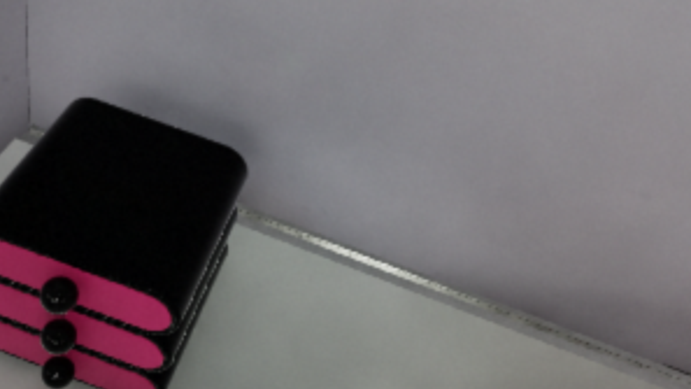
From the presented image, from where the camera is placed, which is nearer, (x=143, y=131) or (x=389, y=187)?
(x=143, y=131)

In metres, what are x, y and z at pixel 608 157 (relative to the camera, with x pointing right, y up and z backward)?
(0.269, 0.040, -0.759)

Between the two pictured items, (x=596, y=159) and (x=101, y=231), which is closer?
(x=101, y=231)

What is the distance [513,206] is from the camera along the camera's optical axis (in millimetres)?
829

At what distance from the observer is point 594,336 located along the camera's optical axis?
0.94 m

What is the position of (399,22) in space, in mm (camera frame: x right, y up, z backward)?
(53, 172, -706)

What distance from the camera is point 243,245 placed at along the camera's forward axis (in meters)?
0.86

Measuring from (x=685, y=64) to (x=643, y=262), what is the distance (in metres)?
0.26

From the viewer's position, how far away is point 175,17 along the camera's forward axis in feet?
2.48

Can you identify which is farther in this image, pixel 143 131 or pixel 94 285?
pixel 143 131

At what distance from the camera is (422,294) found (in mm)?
904

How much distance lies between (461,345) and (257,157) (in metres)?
0.33

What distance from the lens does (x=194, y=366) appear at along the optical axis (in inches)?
28.78

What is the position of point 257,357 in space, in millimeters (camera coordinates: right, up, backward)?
(-95, -173, -760)

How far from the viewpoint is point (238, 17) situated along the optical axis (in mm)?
740

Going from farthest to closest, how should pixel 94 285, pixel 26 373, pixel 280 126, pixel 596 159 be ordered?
pixel 280 126 → pixel 596 159 → pixel 26 373 → pixel 94 285

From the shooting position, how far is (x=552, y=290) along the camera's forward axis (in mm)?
901

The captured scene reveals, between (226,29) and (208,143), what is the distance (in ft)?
0.47

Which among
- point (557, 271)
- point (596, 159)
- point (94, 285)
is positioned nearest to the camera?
point (94, 285)

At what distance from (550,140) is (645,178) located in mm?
104

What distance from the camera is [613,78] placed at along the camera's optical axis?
699 millimetres

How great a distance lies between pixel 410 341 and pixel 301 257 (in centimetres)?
16.1

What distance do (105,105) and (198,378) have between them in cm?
29.1
